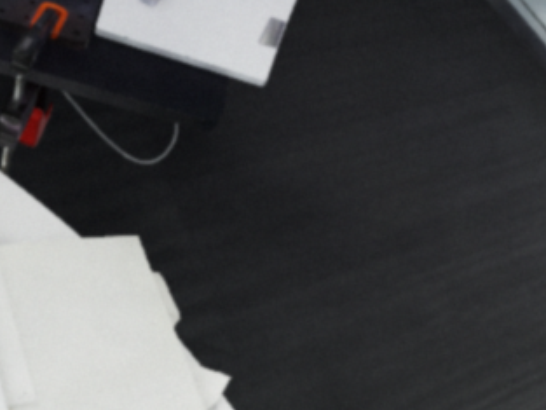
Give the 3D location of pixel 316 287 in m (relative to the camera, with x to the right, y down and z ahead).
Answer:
(0.087, 0.163, 2.223)

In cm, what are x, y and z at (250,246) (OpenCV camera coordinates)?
(-4.4, 8.3, 223.5)

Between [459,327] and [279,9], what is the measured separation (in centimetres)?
112.3

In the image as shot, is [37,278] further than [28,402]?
Yes

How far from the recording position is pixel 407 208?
7.989ft

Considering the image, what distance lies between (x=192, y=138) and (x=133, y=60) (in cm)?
114.5

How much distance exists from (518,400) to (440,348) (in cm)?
19.0

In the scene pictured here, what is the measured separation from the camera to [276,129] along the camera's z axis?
2.46 meters

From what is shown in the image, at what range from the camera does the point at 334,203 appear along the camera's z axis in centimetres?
237.7

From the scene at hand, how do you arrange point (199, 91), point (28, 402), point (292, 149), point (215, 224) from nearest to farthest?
point (28, 402) → point (199, 91) → point (215, 224) → point (292, 149)

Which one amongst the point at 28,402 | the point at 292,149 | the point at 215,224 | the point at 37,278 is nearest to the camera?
the point at 28,402

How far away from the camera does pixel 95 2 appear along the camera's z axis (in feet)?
4.06

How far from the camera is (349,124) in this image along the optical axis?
254.0 centimetres

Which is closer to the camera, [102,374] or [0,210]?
[102,374]

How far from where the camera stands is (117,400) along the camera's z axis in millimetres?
1075

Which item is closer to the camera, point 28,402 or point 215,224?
point 28,402

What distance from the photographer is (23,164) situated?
2189 mm

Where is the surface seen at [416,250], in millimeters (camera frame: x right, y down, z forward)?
(304, 96, 2367)

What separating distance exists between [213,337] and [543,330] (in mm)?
732

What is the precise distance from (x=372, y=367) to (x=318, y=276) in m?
0.22

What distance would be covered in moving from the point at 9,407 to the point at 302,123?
1.53 meters

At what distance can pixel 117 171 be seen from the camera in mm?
2249

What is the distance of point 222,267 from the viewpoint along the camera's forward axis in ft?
7.16
